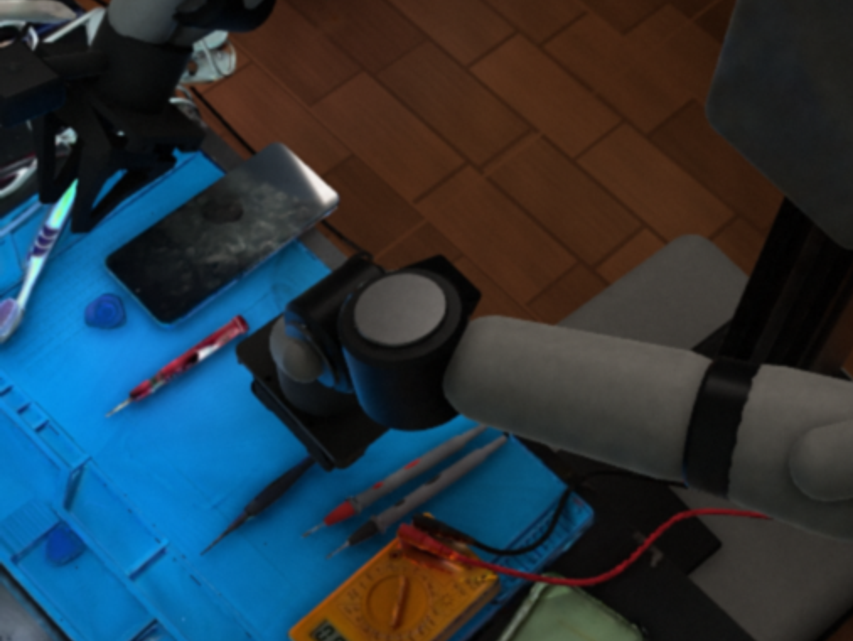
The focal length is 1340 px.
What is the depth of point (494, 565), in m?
0.83
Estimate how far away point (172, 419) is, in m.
0.90
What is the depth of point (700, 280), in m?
1.63
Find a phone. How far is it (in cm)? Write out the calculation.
Pixel: (174, 267)
Edges: (133, 297), (310, 168)
Size in pixels = √((310 - 133)² + (297 - 168)²) = 219 px
True size ≈ 16.1 cm
Distance = focal length · true size / size in pixels = 1340 · 16.1 / 219 = 98.5 cm
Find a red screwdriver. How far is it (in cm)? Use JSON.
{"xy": [225, 338], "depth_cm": 92.0}
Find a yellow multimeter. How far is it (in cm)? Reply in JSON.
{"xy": [393, 616], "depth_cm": 81.6}
